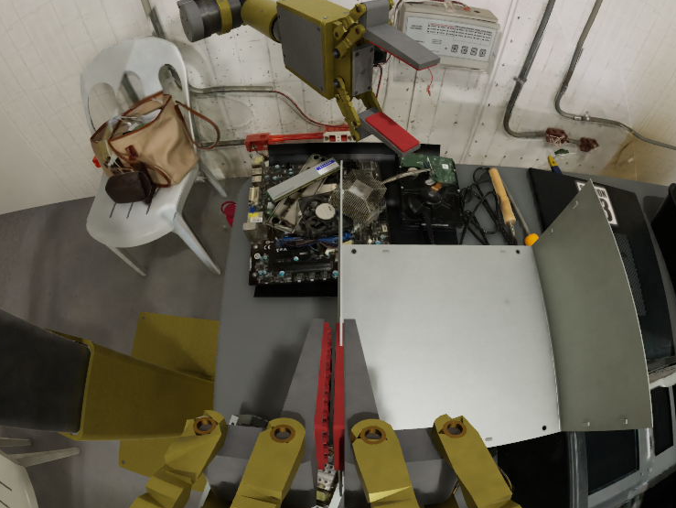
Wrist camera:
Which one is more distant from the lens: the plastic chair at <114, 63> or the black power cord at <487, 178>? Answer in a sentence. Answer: In terms of distance to the camera, between the plastic chair at <114, 63> and the black power cord at <487, 178> the larger belongs to the plastic chair.
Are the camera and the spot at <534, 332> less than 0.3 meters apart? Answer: Yes.
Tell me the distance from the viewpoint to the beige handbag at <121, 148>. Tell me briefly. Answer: The depth of the beige handbag at <121, 148> is 85.1 centimeters.
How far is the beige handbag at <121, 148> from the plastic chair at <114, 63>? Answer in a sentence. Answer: A string stretched from the beige handbag at <121, 148> to the plastic chair at <114, 63> would measure 31.8 centimeters.
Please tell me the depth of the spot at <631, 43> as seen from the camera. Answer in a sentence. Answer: The spot at <631, 43> appears at a camera distance of 73.7 centimeters.
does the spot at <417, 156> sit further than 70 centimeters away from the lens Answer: No.
